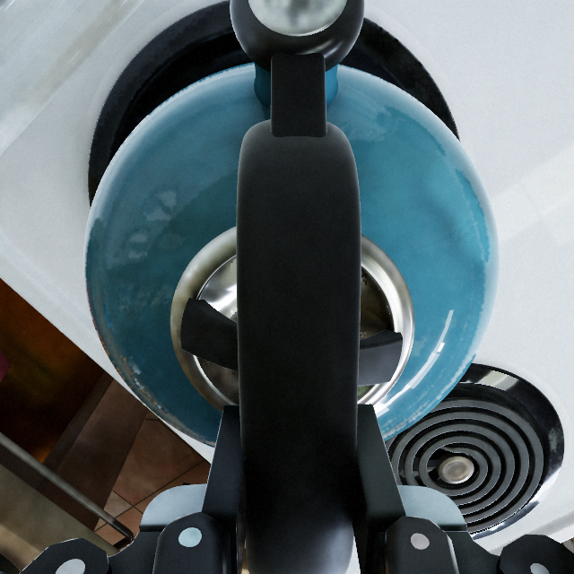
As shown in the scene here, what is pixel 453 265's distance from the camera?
181mm

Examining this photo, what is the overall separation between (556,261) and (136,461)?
1544 millimetres

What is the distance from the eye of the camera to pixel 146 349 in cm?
19.1

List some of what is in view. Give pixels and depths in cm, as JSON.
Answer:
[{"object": "blue kettle", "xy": [298, 110], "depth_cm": 12.5}]

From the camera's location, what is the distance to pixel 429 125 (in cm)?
18.4

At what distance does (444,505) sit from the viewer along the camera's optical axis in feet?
0.31

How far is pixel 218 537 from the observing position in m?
0.08

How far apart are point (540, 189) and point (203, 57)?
0.23 meters

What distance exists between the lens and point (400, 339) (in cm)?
17.3

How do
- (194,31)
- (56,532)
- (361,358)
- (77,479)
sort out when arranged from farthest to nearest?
(77,479) → (56,532) → (194,31) → (361,358)

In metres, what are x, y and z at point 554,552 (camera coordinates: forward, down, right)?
(0.079, 0.045, 0.045)

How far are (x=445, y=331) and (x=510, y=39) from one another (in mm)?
190

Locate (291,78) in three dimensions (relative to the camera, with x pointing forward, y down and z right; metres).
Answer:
(0.127, -0.057, 0.001)

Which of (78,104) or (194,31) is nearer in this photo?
(194,31)

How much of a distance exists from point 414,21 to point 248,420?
25.6 cm

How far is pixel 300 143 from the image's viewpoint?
0.12 meters

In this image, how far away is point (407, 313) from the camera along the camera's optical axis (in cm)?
17.6

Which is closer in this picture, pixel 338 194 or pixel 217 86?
pixel 338 194
